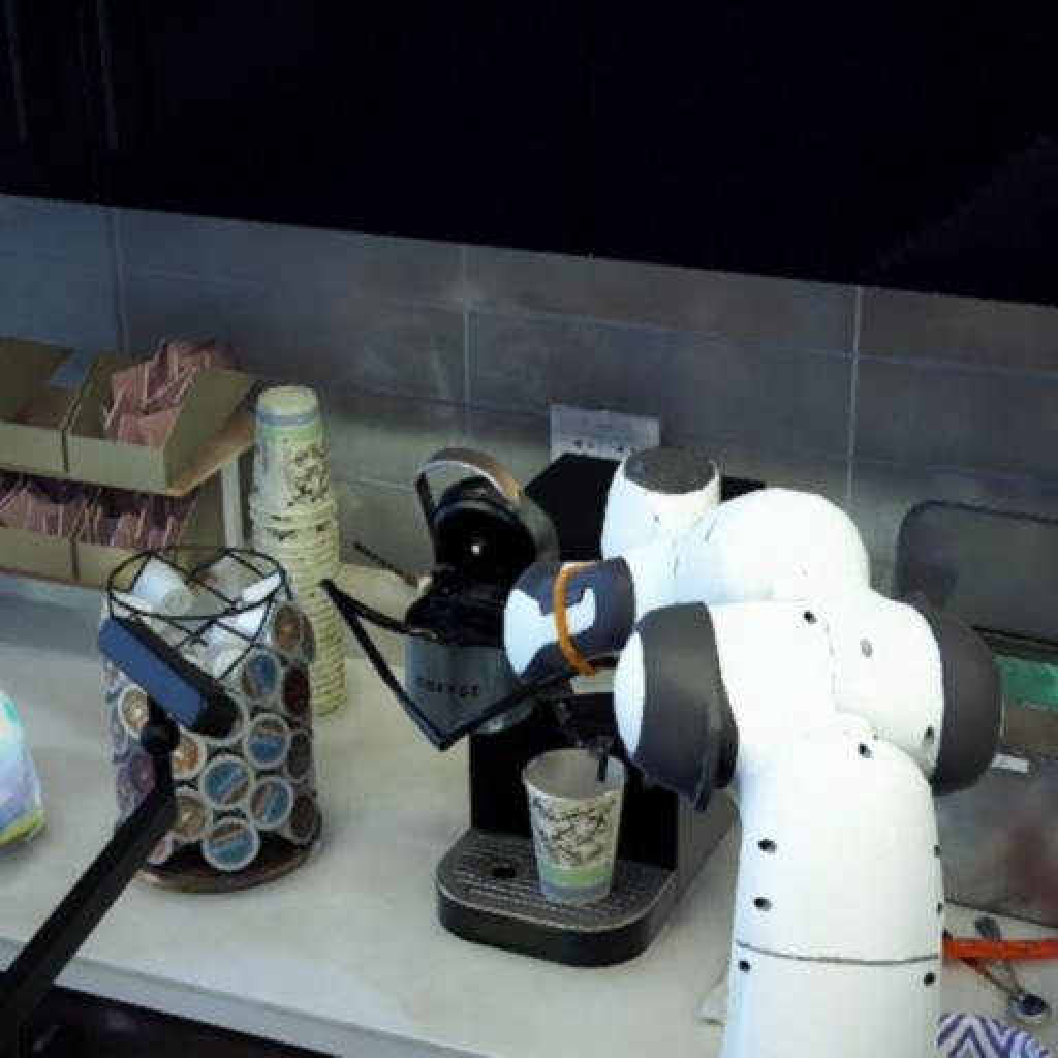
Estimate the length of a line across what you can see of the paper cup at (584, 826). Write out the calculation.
Actual size ~ 7.5 cm
Edge pixels: (531, 818), (617, 832)
Size in the image = sqrt((617 - 531)**2 + (832 - 818)**2) = 87 px
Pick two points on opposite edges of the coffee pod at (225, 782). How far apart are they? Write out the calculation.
Actual size ~ 4.9 cm
Edge pixels: (206, 802), (246, 762)
Size in the image = sqrt((246 - 206)**2 + (802 - 762)**2) = 57 px
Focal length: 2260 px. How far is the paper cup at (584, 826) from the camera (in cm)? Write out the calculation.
Depth = focal length * actual size / size in the image = 2260 * 7.5 / 87 = 194.8 cm
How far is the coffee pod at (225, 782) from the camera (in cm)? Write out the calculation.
Depth = focal length * actual size / size in the image = 2260 * 4.9 / 57 = 194.3 cm
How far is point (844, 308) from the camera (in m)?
2.120
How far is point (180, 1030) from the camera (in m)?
1.963
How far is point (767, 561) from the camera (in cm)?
130.3
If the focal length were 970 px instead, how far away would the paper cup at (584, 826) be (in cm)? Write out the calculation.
Depth = focal length * actual size / size in the image = 970 * 7.5 / 87 = 83.6 cm
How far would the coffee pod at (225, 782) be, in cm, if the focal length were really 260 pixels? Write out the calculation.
Depth = focal length * actual size / size in the image = 260 * 4.9 / 57 = 22.4 cm
